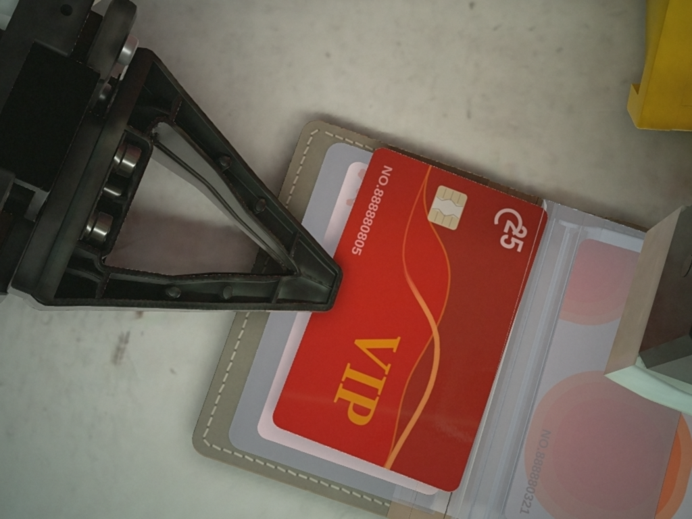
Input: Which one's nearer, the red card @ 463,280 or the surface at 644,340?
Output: the surface at 644,340
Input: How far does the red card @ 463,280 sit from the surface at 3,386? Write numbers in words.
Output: one hundred forty millimetres
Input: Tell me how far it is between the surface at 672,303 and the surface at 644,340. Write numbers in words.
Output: eleven millimetres
